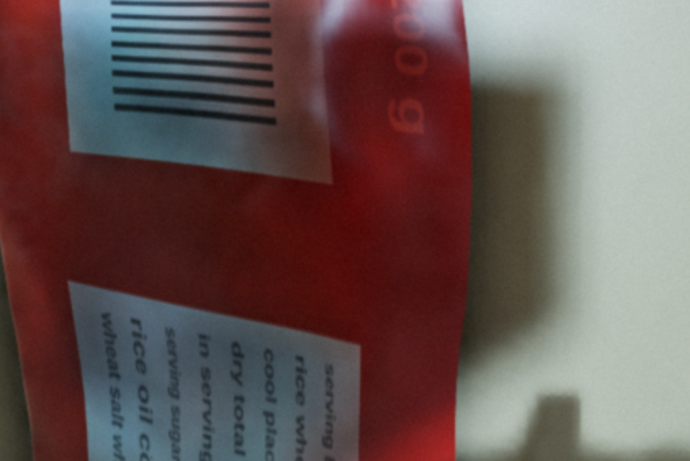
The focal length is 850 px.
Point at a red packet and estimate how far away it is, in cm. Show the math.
Position in the image: (298, 314)
Edge pixels: (0, 243), (469, 234)
Apparent size = √((469 − 0)² + (243 − 234)²) = 469 px
Physical size ≈ 6.7 cm
Distance from the camera = focal length × physical size ÷ apparent size = 850 × 6.7 ÷ 469 = 12.1 cm
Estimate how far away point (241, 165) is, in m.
0.111
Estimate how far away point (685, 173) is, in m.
0.139
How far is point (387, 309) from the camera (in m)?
0.113
